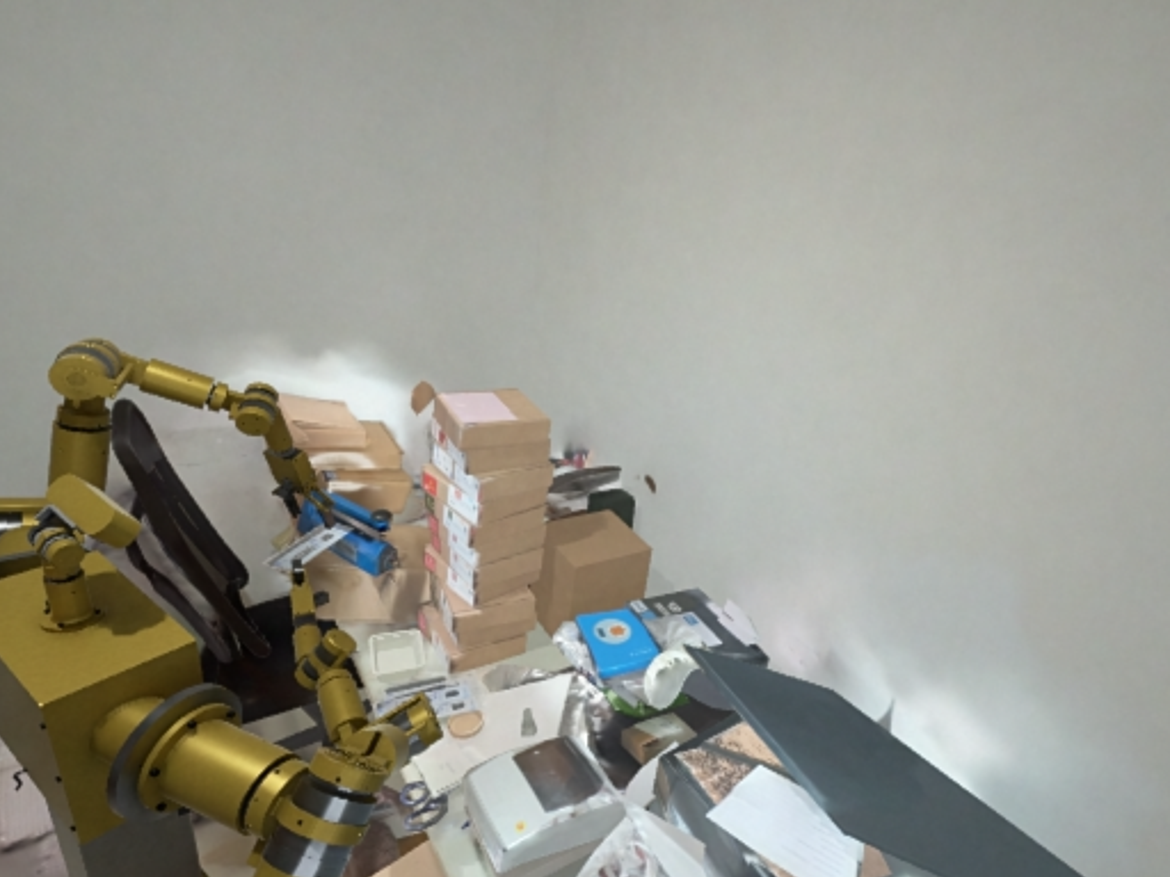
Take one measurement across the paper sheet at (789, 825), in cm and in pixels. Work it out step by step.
Physical size ≈ 25.4 cm
Opposite edges: (733, 788), (861, 873)
Size in the image = √((861 - 733)² + (873 - 788)²) = 154 px
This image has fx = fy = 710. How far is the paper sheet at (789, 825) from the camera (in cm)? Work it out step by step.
Distance from the camera = focal length · physical size / size in the image = 710 · 25.4 / 154 = 117.1 cm
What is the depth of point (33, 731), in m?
0.92
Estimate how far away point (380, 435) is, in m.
2.33
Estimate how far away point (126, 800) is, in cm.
86.5
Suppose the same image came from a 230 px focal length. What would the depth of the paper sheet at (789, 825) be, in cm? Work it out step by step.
Distance from the camera = focal length · physical size / size in the image = 230 · 25.4 / 154 = 37.9 cm
